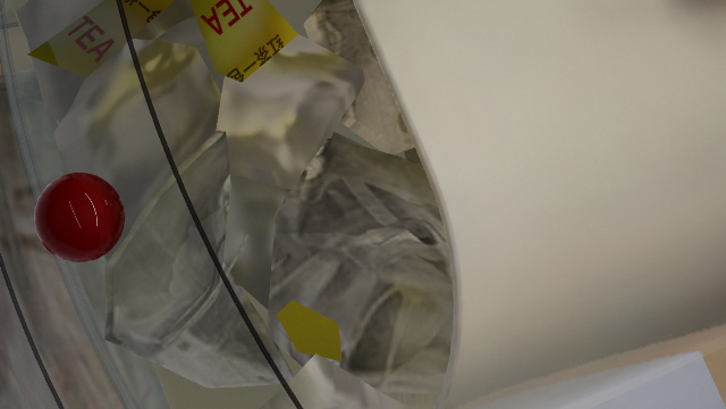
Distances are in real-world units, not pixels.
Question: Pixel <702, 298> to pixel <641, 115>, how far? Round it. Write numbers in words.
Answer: four centimetres

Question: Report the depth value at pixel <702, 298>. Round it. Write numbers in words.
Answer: thirty-six centimetres

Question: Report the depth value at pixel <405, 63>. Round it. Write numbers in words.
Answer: thirty-two centimetres

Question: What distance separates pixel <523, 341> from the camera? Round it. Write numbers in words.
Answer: thirty-three centimetres

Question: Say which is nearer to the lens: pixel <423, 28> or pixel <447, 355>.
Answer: pixel <423, 28>

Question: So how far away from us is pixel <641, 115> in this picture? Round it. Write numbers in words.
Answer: thirty-four centimetres

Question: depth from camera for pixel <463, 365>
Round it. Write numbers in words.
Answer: thirty-two centimetres

